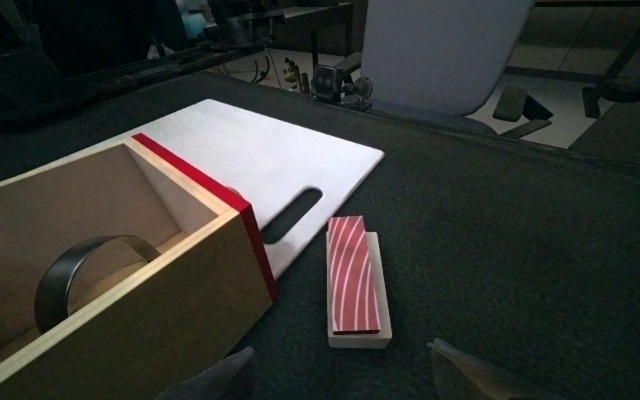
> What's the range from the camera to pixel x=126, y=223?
approximately 157 millimetres
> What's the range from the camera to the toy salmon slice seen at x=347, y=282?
approximately 129 millimetres
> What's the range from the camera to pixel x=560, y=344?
approximately 131 millimetres
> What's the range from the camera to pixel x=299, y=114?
approximately 371 millimetres
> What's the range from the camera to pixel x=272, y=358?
approximately 134 millimetres
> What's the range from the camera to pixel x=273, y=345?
approximately 139 millimetres
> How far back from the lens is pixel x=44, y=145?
approximately 347 millimetres
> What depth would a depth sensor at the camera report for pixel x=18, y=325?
approximately 133 millimetres
